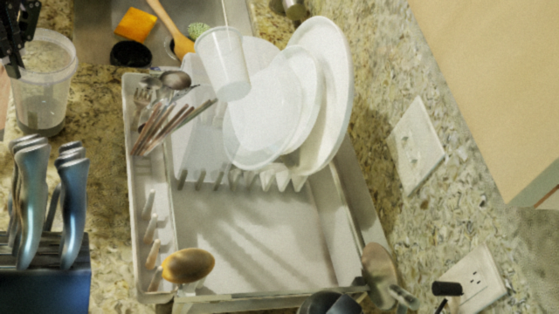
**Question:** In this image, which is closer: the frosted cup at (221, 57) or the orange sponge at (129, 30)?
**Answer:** the frosted cup

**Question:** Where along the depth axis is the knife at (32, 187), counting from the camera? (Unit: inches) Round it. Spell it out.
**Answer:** twenty-two inches

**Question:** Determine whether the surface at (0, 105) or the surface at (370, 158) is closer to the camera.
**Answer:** the surface at (370, 158)

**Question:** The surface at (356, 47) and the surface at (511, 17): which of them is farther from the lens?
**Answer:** the surface at (356, 47)

